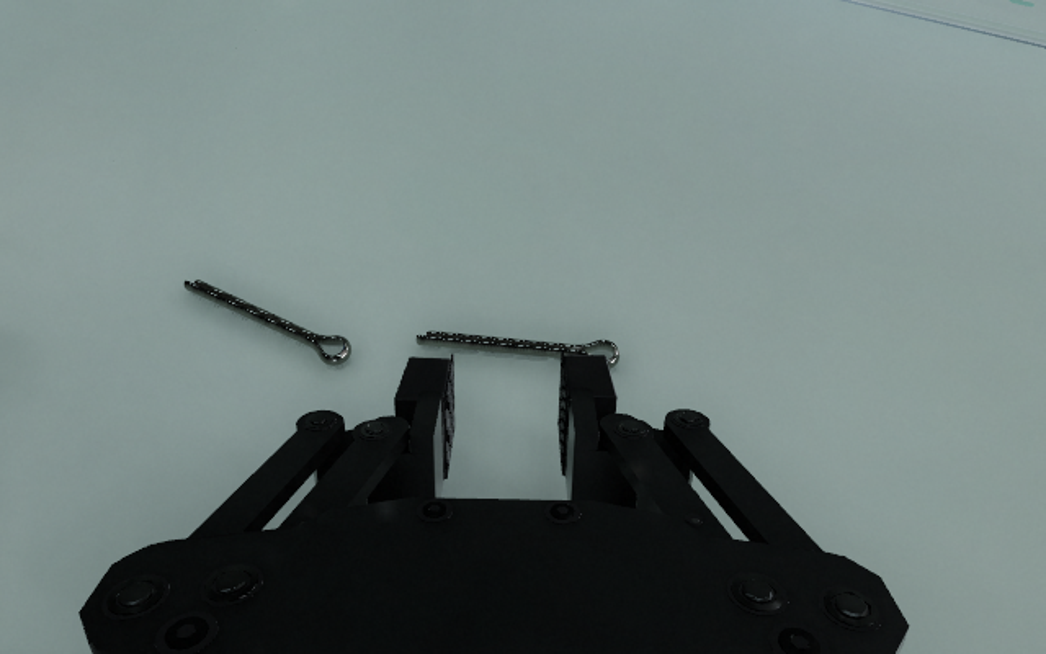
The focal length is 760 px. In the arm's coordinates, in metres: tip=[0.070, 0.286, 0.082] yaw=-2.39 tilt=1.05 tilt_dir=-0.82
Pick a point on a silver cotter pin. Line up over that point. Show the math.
Silver cotter pin: pixel (518, 349)
Going straight down, the gripper lands at: (509, 456)
Gap right in the image ≈ 0.003 m
Gap up in the image ≈ 0.029 m
Image right, in the arm's axes = (cos(yaw), sin(yaw)) = (cos(-2.39), sin(-2.39)) = (-0.731, -0.683)
Image up, in the arm's axes = (-sin(yaw), cos(yaw)) = (0.683, -0.731)
Move = gap right · image right + gap up · image up = 0.003 · (-0.731, -0.683) + 0.029 · (0.683, -0.731) = (0.018, -0.023) m
Goal = tip + move = (0.070, 0.286) + (0.018, -0.023) = (0.088, 0.263) m
Distance to move = √(0.018² + (-0.023)²) = 0.029 m
Lined up before the move (within 0.02 m)? 0.029 ≥ 0.02, so no
